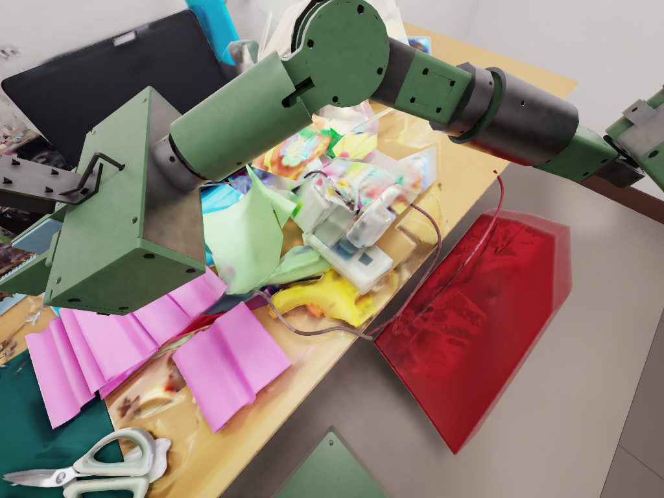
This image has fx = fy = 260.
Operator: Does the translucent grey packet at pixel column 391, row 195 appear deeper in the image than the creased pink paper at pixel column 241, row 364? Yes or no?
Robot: Yes
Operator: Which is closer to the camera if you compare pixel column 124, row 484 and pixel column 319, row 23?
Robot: Pixel column 319, row 23
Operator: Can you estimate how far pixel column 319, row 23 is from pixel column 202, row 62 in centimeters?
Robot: 44.8 cm
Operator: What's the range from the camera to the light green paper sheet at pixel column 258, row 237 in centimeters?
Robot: 39.7 cm
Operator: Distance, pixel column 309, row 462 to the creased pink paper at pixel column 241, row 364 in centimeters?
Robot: 54.9 cm
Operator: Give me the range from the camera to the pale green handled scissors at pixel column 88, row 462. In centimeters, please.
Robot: 28.8 cm
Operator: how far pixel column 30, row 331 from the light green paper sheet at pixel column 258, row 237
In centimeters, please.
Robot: 36.0 cm
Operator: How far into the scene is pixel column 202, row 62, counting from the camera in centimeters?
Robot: 45.8 cm
